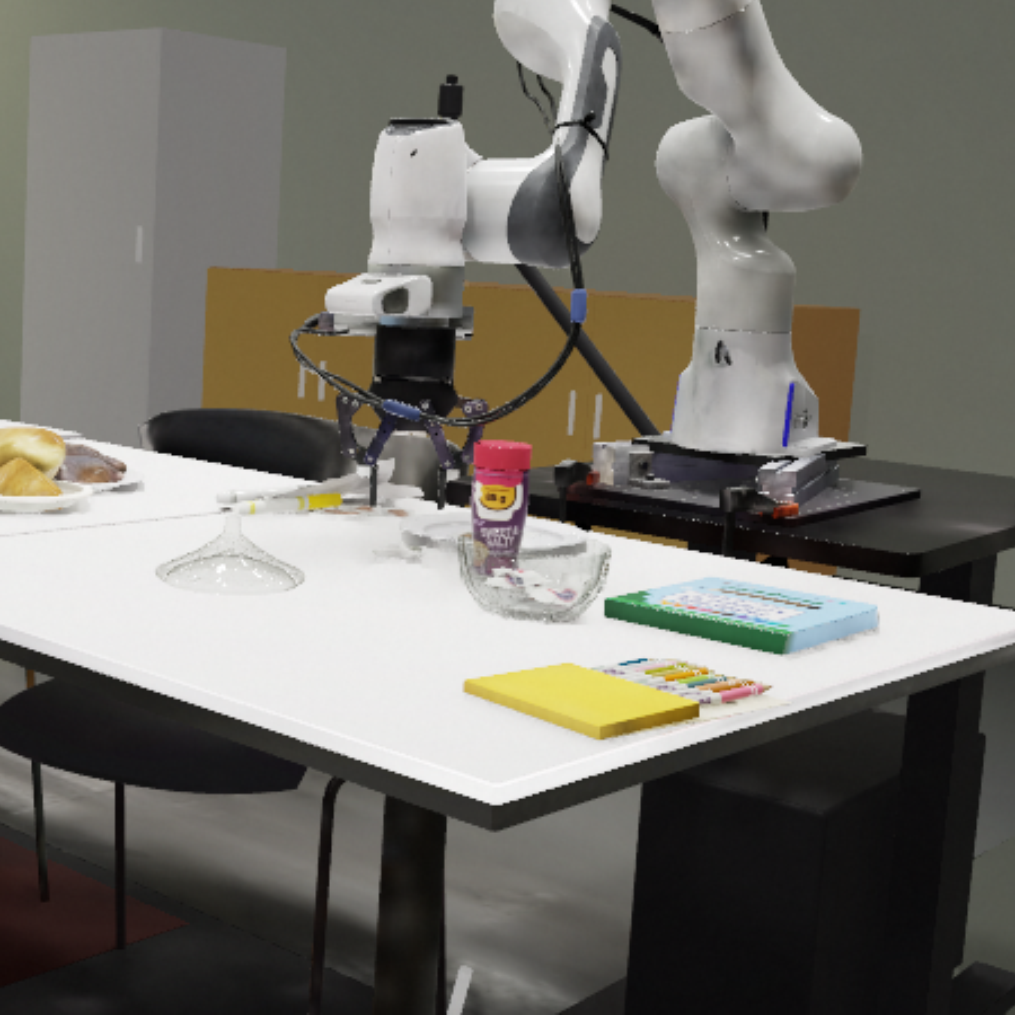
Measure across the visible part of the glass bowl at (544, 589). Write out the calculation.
Real size: about 11.5 cm
Edge pixels: (460, 570), (606, 580)
Apparent size = sqrt((606 - 460)^2 + (580 - 570)^2) = 146 px
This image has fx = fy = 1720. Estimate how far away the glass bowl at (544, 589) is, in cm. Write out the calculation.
Distance = focal length * real size / apparent size = 1720 * 11.5 / 146 = 135.5 cm
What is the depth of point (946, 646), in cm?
134.5
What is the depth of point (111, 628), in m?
1.26
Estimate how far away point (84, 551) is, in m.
1.55
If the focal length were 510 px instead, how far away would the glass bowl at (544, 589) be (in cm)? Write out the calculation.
Distance = focal length * real size / apparent size = 510 * 11.5 / 146 = 40.2 cm
